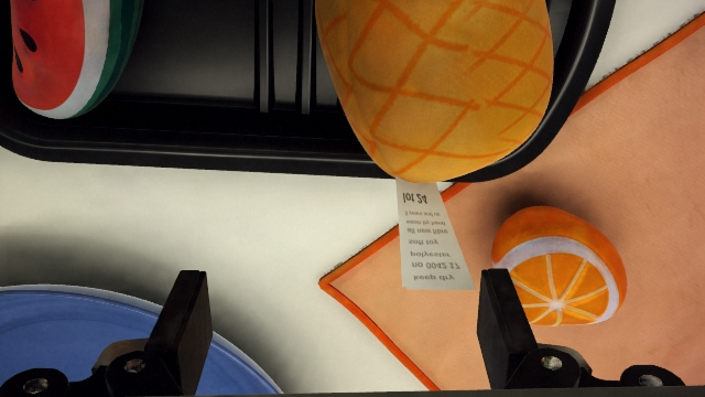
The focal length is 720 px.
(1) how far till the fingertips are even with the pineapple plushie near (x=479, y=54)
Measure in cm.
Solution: 4.2 cm
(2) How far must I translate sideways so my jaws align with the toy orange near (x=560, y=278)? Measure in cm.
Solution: right by 8.4 cm
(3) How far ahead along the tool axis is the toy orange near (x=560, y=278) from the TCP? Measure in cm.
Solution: 7.1 cm
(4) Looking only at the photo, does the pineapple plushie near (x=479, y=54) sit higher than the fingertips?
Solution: yes
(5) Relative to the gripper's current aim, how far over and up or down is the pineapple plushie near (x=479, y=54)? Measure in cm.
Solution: right by 4.0 cm, then up by 5.3 cm
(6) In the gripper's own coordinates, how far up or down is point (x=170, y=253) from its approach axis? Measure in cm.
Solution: down by 6.4 cm
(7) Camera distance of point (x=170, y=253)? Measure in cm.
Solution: 34.2 cm
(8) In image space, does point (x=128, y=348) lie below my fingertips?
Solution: yes
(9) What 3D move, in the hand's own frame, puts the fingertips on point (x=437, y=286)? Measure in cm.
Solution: right by 2.9 cm, then down by 1.8 cm, then forward by 2.5 cm
